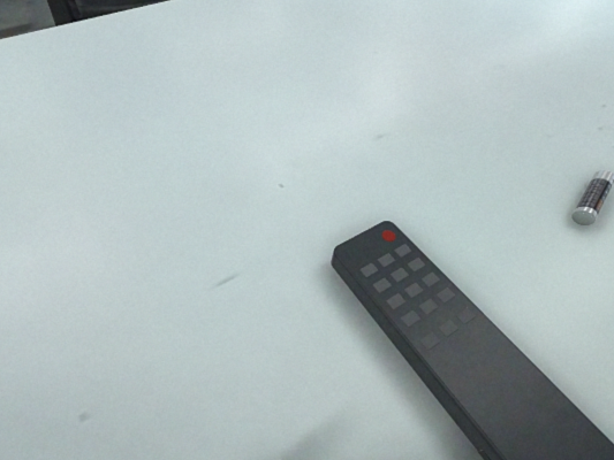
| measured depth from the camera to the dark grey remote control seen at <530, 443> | 137 mm |
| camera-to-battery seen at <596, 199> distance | 215 mm |
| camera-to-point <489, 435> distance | 137 mm |
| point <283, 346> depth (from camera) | 161 mm |
